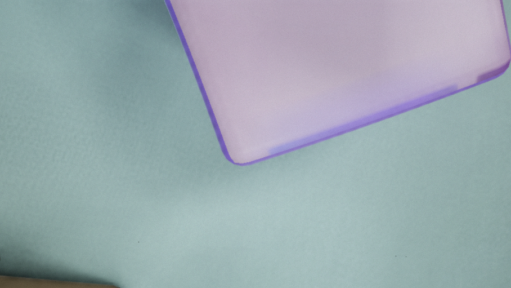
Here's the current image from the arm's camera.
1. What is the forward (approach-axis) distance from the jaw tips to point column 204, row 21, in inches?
Measured along the approach axis, the fingertips are short of point column 204, row 21 by 1.8 inches.
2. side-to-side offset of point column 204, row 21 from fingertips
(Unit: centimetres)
The horizontal offset in the image from the tool tip to point column 204, row 21 is 1.8 centimetres left.
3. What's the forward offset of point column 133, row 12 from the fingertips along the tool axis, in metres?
Ignoring sideways offset, point column 133, row 12 is ahead of the fingertips along the tool axis by 0.171 metres.
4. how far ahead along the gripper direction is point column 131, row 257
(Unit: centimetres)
Point column 131, row 257 lies ahead of the gripper tips, along the gripper axis, by 16.9 centimetres.
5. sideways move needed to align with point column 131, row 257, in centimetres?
The left/right gap between the gripper fingers and point column 131, row 257 measures 7.1 centimetres left.
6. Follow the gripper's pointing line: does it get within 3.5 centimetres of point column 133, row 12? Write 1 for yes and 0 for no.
0
